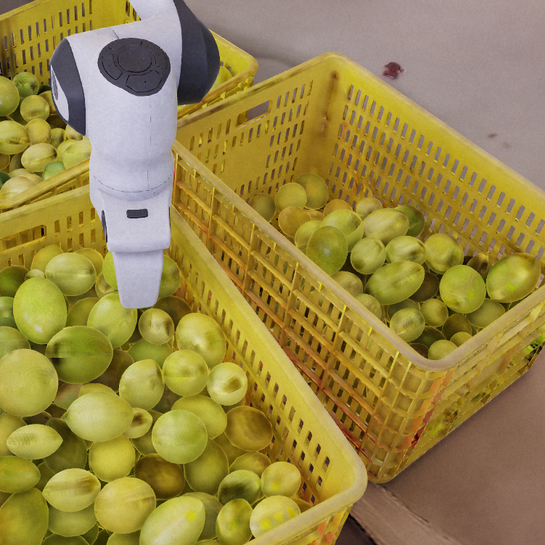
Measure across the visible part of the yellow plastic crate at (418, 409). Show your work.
Real span ≈ 52.6 cm
Opposite edges: (283, 71), (507, 386)
Span in pixels = √((507 - 283)² + (386 - 71)²) = 387 px
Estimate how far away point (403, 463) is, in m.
1.084
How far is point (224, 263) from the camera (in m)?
1.176
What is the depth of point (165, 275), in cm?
102.5
